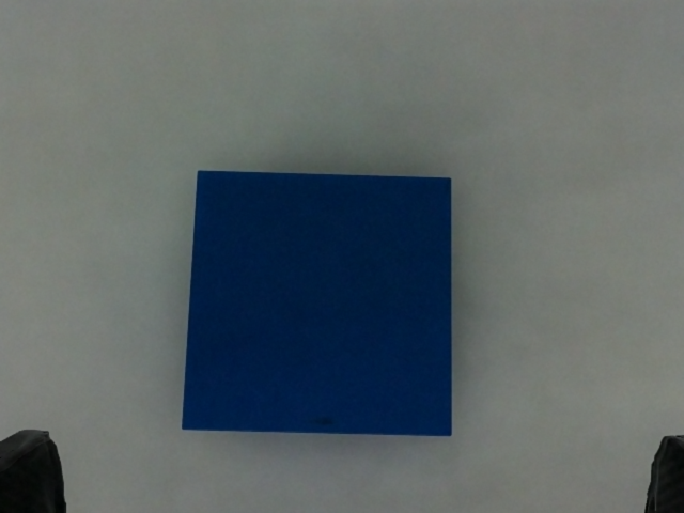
the blue cube located at (x=316, y=254) to the spot at (x=608, y=348) straight line = 3.6 inches.
measured distance the spot at (x=100, y=248) to the spot at (x=665, y=48) = 6.4 inches.
sensor-to-blue cube located at (x=316, y=254) distance = 5.7 inches.
the spot at (x=665, y=48) camera distance = 8.2 inches.
the spot at (x=608, y=348) depth value = 7.6 inches.
the spot at (x=100, y=248) z distance from camera = 7.7 inches.
sensor-to-spot at (x=529, y=350) distance = 7.6 inches.
